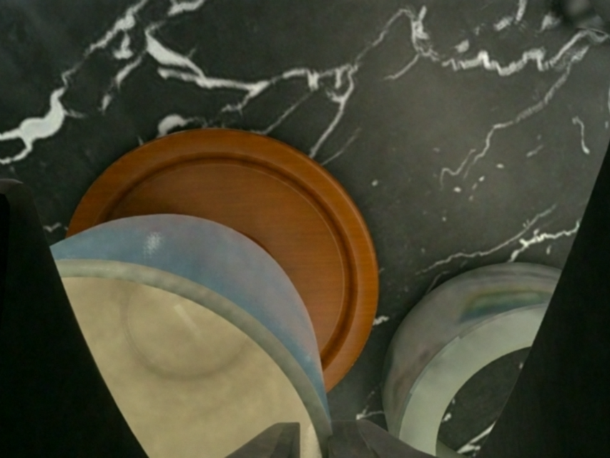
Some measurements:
### From where this photo was taken, how far away is the point at [582, 49]? A rough figure will do.
20 cm

### Give me the range from the camera to the point at [543, 15]. A rough figure will do.
20 cm

### Which has the larger distance to the camera, the point at [329, 27] or the point at [477, 431]?
the point at [477, 431]

### how far between the point at [582, 49] and the point at [38, 115]
A rough figure will do.
19 cm

### Give me the depth of the point at [38, 115]. A rough figure will do.
21 cm

